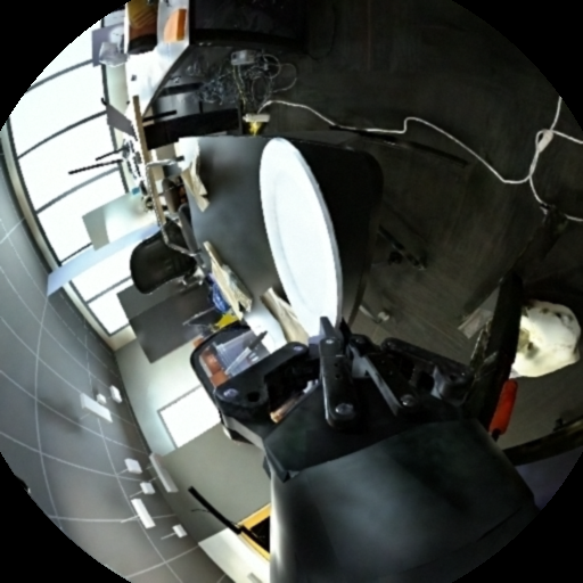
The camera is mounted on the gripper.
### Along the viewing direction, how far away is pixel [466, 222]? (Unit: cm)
approximately 61.9 cm

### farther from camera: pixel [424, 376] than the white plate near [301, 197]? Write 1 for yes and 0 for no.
0

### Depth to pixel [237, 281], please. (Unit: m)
approximately 0.476 m

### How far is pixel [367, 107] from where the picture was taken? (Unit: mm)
approximately 663 mm

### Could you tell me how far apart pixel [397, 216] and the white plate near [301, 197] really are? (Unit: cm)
approximately 84.0 cm

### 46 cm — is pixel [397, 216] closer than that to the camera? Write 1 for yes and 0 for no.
0

